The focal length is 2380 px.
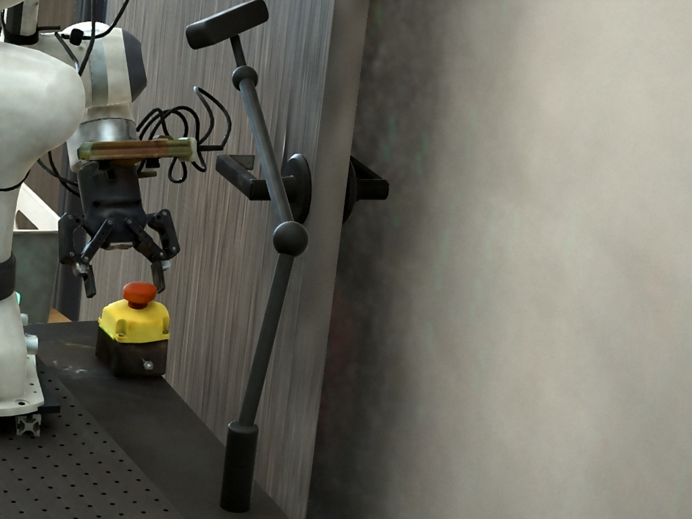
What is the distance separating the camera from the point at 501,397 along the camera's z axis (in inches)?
115.29

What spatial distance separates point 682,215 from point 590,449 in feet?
1.093

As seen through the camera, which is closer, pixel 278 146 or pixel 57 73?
pixel 57 73

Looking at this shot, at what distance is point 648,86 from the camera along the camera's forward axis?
8.579ft

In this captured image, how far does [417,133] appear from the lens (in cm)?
308.9

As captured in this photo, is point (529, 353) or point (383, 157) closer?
point (529, 353)

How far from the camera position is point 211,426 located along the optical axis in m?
3.308

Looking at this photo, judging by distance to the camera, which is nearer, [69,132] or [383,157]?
[69,132]

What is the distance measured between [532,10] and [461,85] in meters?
0.194

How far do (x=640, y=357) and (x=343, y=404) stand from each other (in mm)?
747

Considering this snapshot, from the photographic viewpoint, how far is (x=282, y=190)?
2647mm

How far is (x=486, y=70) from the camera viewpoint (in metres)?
2.925

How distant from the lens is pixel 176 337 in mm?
3448

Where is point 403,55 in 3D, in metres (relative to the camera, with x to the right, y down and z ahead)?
(0.076, -0.267, 3.114)

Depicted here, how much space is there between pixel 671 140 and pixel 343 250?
0.807 m

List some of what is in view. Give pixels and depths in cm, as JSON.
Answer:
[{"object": "emergency stop button", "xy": [138, 353], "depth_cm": 287.8}]

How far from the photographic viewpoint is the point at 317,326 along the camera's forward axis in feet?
9.872

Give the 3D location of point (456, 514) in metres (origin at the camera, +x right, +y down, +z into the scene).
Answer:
(0.141, 0.326, 3.043)
